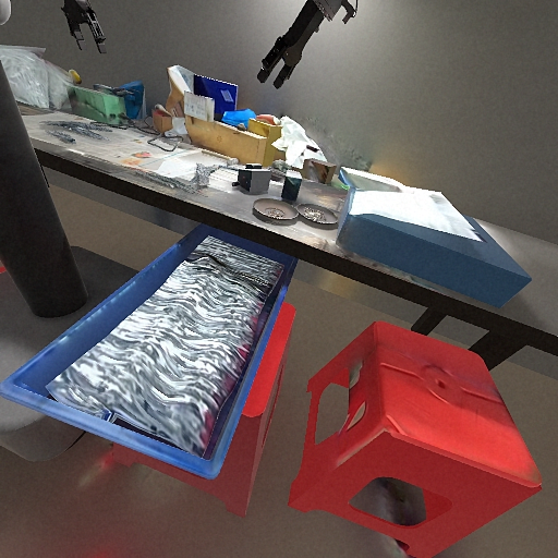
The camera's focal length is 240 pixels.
3D distance between the mustard box located at x=267, y=126 and the blue box located at x=421, y=232:
65.9 centimeters.
distance camera to the blue crate located at x=35, y=374:
31.3 centimeters.
Euclidean distance the point at x=279, y=349 to the blue crate located at x=35, y=374:
36.7 centimeters.
nearer to lens (the blue box located at x=421, y=232 / the brown block located at x=325, y=169):
The blue box.
